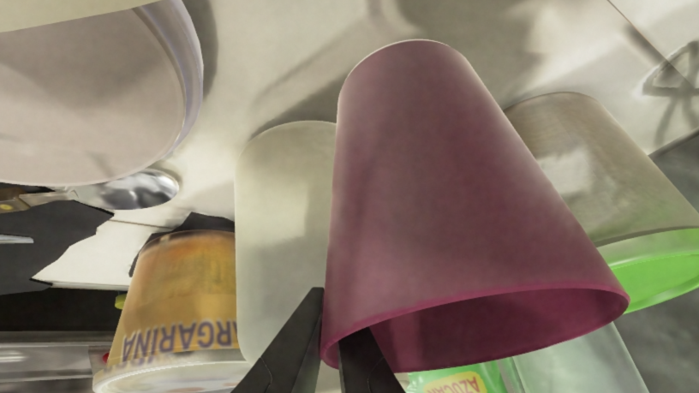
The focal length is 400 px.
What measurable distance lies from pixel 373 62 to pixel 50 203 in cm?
24.6

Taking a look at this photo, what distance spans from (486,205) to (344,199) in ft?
0.143

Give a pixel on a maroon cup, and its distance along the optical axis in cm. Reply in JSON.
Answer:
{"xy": [470, 195], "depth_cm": 10.0}

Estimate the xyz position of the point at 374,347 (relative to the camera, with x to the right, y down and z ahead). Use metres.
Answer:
(0.006, 0.038, 0.100)

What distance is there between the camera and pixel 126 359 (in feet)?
0.878

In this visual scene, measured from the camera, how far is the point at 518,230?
0.093 metres

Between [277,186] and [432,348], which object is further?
[277,186]

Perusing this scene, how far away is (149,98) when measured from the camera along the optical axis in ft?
0.606

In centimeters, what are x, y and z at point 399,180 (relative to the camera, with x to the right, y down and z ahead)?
(1.4, -0.4, 11.0)

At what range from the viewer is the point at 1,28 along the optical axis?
0.086ft

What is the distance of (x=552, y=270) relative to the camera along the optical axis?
86mm

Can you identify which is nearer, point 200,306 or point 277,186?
point 277,186

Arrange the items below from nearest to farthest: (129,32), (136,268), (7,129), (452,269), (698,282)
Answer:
1. (452,269)
2. (129,32)
3. (7,129)
4. (698,282)
5. (136,268)

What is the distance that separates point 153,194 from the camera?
0.903 feet

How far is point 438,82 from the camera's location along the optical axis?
133 millimetres

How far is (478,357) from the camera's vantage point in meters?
0.154

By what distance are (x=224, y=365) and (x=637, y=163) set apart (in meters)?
0.295

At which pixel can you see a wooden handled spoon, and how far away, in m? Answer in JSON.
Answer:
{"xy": [149, 189], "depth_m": 0.273}
